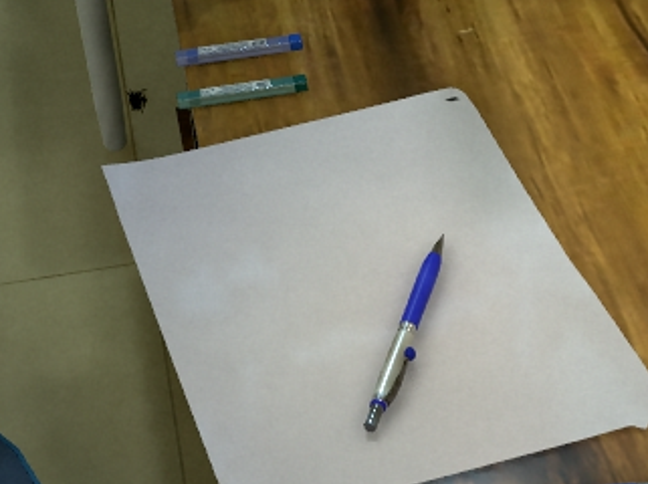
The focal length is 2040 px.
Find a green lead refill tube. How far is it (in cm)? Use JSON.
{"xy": [237, 91], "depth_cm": 118.5}
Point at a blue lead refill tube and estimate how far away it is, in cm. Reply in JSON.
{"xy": [257, 45], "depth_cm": 122.2}
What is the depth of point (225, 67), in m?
1.216
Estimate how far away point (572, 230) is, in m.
1.083
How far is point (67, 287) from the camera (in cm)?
176.5
